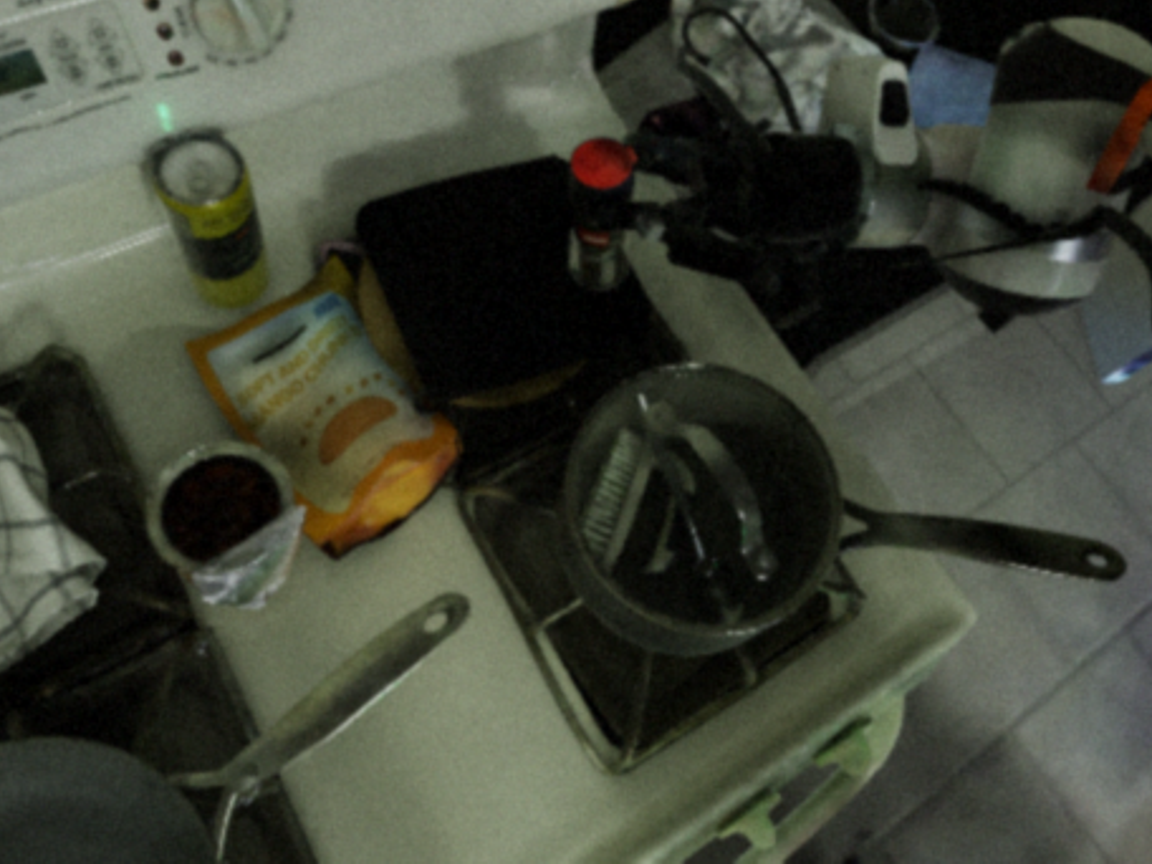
Q: Can you tell me whether the clear pot lid seen at (759, 529) or the drink can seen at (238, 261) is closer to the camera?
A: The clear pot lid
Q: how wide the clear pot lid seen at (759, 529) is? In metres, please.
A: ~0.169 m
Q: Measure the width of the drink can seen at (238, 261) from the image. In metres, please.
A: ~0.057 m
